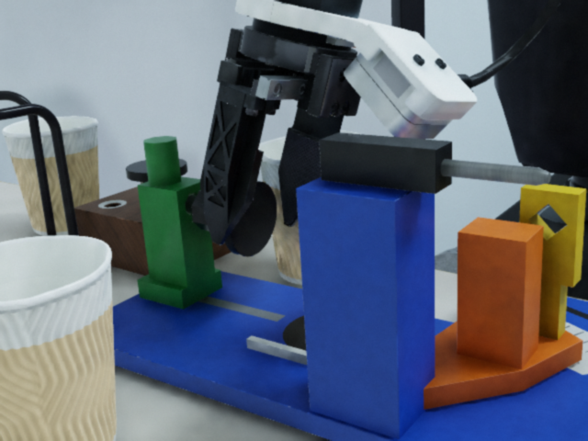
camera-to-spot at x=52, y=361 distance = 0.278 m.
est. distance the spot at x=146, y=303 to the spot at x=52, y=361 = 0.153 m.
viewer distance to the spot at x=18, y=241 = 0.326 m.
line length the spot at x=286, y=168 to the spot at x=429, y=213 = 0.140 m.
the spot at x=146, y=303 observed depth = 0.430 m.
